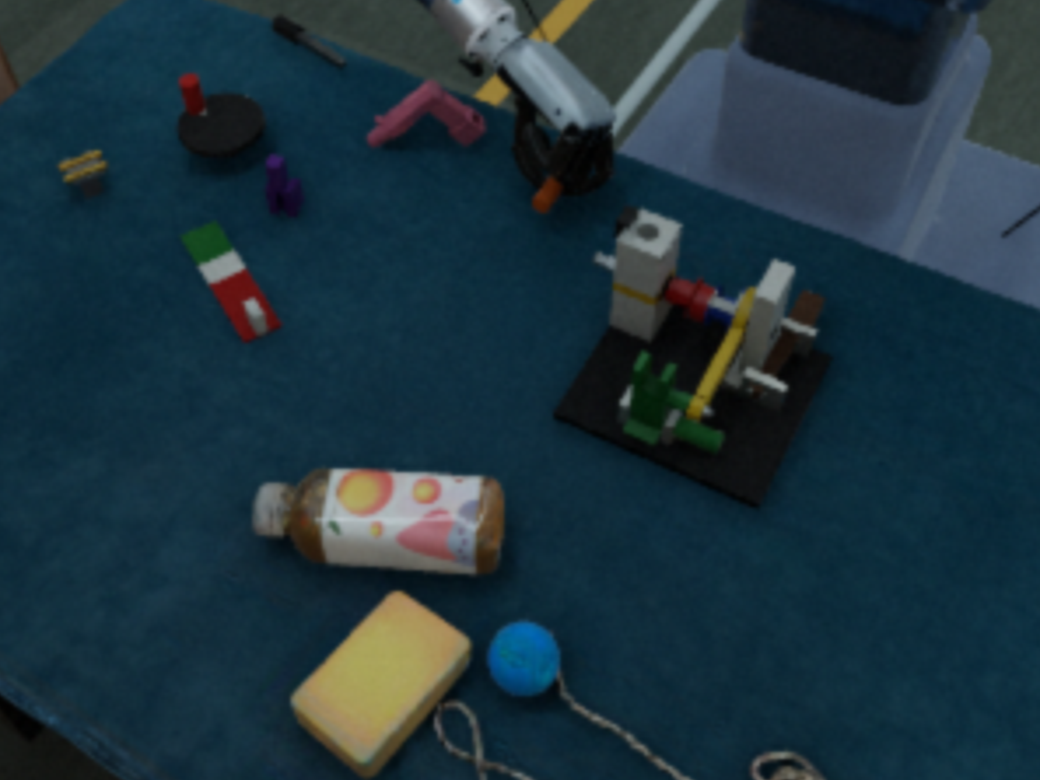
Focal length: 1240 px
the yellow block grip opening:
7.5 centimetres.
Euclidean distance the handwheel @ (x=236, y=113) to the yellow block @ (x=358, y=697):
60.1 centimetres.
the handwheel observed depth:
119.9 centimetres.
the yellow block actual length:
11.2 centimetres.
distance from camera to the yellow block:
83.1 centimetres.
